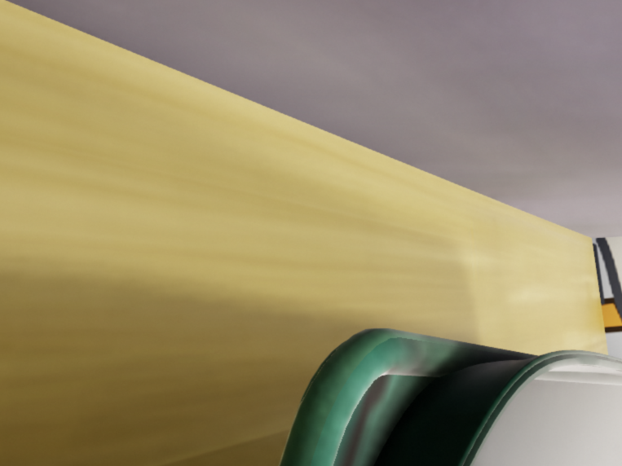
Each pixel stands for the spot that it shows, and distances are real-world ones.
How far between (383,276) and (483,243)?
0.13 m

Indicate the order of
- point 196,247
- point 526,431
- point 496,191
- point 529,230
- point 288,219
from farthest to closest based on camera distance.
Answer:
point 529,230 → point 496,191 → point 288,219 → point 196,247 → point 526,431

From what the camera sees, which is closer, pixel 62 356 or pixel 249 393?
pixel 62 356

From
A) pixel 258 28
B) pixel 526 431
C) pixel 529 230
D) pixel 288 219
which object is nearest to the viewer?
pixel 526 431

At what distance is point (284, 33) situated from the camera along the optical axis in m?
0.15

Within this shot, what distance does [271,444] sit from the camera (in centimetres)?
19.1

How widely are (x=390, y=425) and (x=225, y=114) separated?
0.13 metres

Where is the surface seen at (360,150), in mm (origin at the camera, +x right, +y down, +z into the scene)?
(17, -29, 264)

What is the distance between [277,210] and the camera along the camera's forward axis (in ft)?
0.69

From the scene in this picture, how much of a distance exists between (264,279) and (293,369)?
0.087 feet

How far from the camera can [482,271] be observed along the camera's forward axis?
0.37 metres

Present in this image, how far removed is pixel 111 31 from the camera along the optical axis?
6.00 inches

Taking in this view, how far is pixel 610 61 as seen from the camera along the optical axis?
0.545ft

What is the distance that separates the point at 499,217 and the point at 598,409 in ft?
0.79

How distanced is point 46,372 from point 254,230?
0.249 feet

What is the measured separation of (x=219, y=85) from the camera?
0.628ft

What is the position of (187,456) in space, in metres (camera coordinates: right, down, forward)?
(-0.026, 0.047, 0.163)

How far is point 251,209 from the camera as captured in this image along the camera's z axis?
0.650 ft

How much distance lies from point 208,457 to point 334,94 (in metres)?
0.10

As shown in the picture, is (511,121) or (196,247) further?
(511,121)

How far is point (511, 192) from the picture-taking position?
0.38m

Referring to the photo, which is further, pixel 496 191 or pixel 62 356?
pixel 496 191

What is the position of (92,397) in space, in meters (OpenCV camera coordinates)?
(-0.040, 0.030, 0.142)
